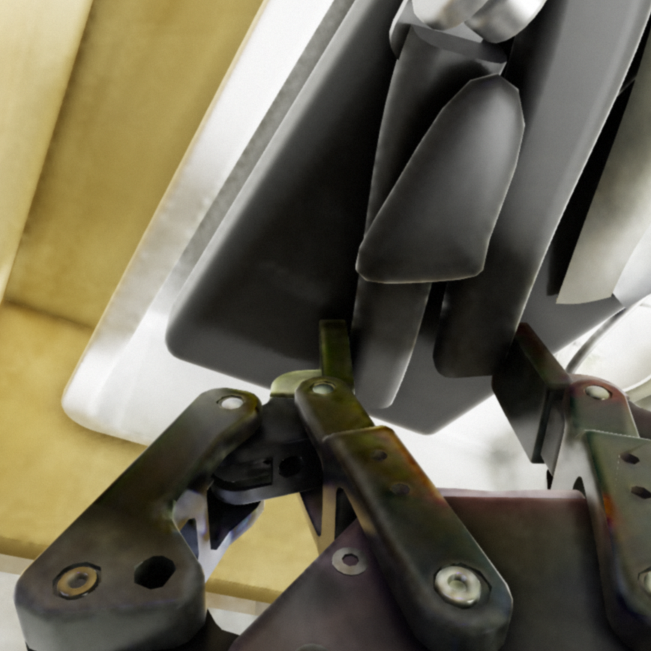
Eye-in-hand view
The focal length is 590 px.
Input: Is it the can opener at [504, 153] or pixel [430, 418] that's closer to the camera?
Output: can opener at [504, 153]
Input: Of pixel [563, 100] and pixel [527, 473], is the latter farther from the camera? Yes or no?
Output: Yes.
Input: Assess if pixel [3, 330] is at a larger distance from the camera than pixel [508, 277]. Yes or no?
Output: Yes.
